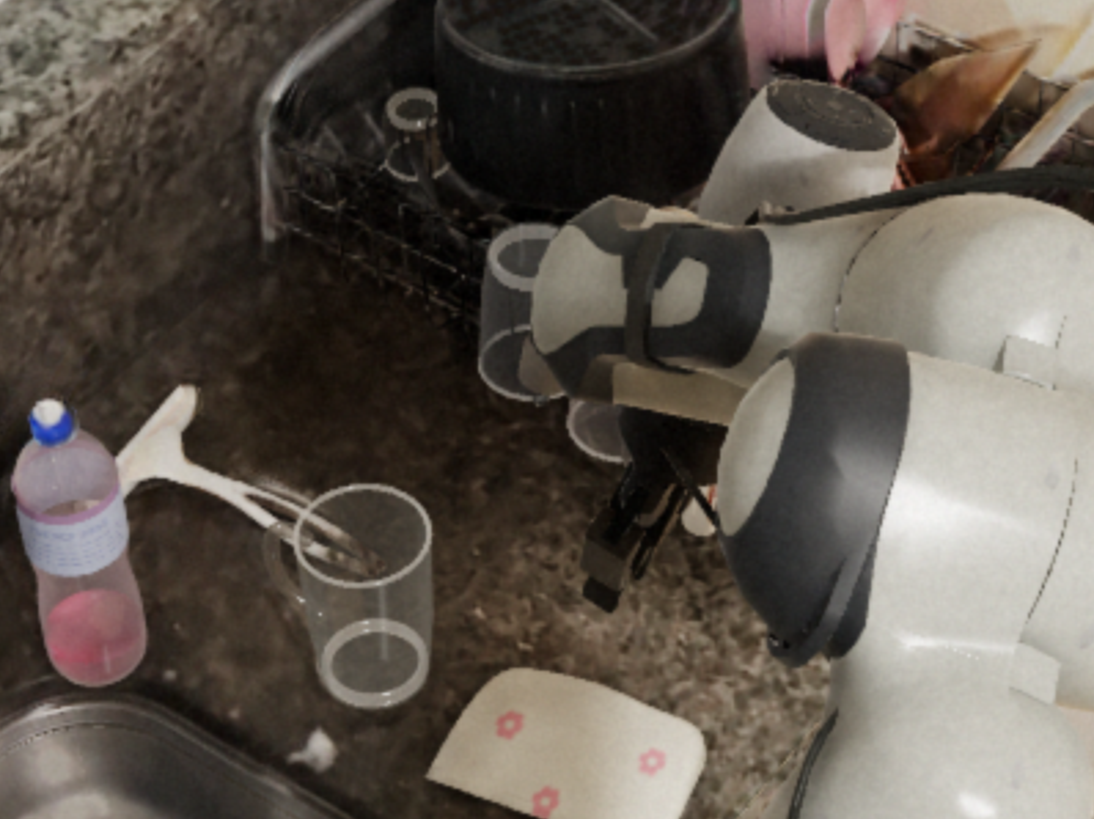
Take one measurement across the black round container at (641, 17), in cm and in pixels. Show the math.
Actual size ≈ 20.5 cm
Edge pixels: (434, 71), (747, 57)
Size in the image = √((747 − 434)² + (71 − 57)²) = 313 px
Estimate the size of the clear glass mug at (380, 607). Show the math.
Actual size ≈ 13.6 cm
Edge pixels: (323, 494), (420, 687)
Size in the image = √((420 − 323)² + (687 − 494)²) = 216 px
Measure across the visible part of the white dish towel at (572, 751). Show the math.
Actual size ≈ 14.8 cm
Edge pixels: (462, 713), (689, 793)
Size in the image = √((689 − 462)² + (793 − 713)²) = 241 px
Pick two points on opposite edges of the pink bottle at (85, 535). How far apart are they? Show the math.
Actual size ≈ 6.2 cm
Edge pixels: (25, 548), (128, 527)
Size in the image = √((128 − 25)² + (548 − 527)²) = 105 px
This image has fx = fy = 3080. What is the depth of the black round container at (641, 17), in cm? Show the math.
Distance from the camera = focal length × actual size ÷ size in the image = 3080 × 20.5 ÷ 313 = 201.7 cm
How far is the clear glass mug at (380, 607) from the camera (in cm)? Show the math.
Distance from the camera = focal length × actual size ÷ size in the image = 3080 × 13.6 ÷ 216 = 193.9 cm
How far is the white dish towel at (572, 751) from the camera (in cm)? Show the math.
Distance from the camera = focal length × actual size ÷ size in the image = 3080 × 14.8 ÷ 241 = 189.1 cm
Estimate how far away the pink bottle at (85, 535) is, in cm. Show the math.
Distance from the camera = focal length × actual size ÷ size in the image = 3080 × 6.2 ÷ 105 = 181.9 cm
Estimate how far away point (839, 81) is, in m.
2.08
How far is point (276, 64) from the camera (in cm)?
209.9
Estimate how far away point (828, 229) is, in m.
1.29
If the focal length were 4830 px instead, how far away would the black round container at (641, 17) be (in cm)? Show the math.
Distance from the camera = focal length × actual size ÷ size in the image = 4830 × 20.5 ÷ 313 = 316.3 cm
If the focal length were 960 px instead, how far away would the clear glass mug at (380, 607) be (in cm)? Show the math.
Distance from the camera = focal length × actual size ÷ size in the image = 960 × 13.6 ÷ 216 = 60.4 cm
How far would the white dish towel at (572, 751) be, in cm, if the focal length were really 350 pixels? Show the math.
Distance from the camera = focal length × actual size ÷ size in the image = 350 × 14.8 ÷ 241 = 21.5 cm
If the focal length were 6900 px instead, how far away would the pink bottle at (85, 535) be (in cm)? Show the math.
Distance from the camera = focal length × actual size ÷ size in the image = 6900 × 6.2 ÷ 105 = 407.4 cm
